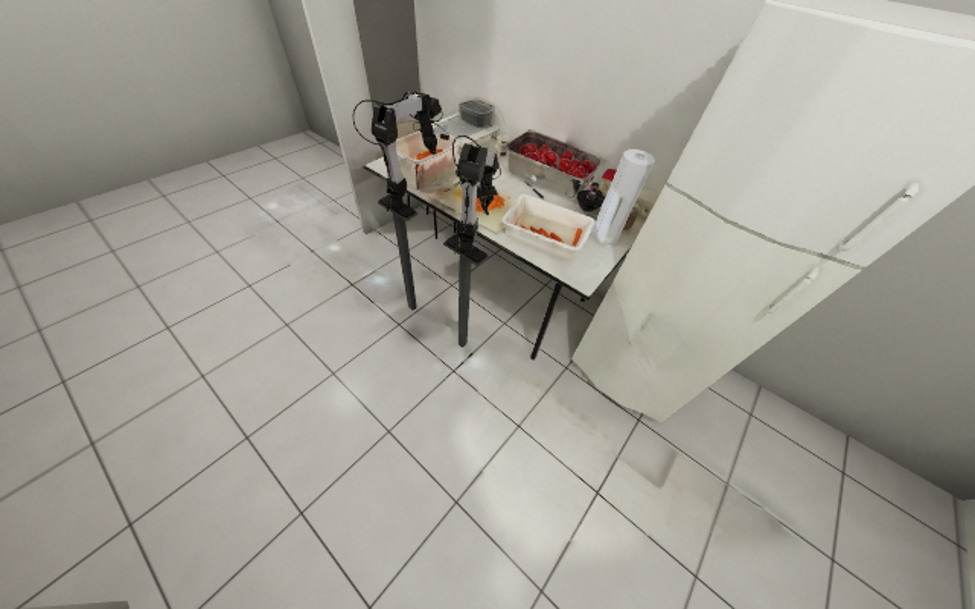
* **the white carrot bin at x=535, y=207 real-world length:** 0.4m
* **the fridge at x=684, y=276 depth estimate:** 1.3m
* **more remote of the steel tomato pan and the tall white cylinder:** the steel tomato pan
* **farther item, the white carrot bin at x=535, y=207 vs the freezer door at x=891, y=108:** the white carrot bin
